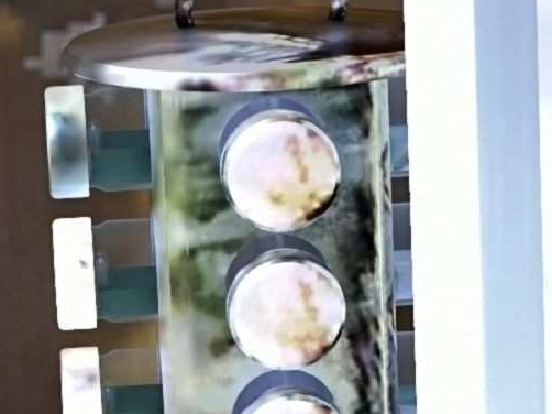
the surface at (305, 393) depth estimate:
1.24 m
the surface at (113, 62) depth estimate:
1.25 m
the surface at (81, 244) depth estimate:
1.29 m
the surface at (295, 399) depth estimate:
1.24 m
the surface at (316, 272) depth estimate:
1.22 m
